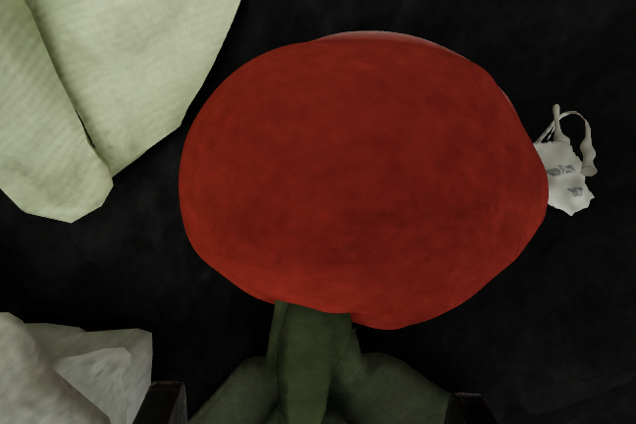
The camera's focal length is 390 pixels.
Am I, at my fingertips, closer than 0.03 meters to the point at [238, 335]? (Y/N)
N
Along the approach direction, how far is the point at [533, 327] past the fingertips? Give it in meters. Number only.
0.047
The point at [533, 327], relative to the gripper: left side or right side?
right
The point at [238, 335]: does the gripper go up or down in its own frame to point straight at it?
down
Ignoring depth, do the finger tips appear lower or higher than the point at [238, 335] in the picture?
lower
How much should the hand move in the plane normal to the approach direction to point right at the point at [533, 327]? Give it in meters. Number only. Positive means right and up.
[0.086, -0.011]
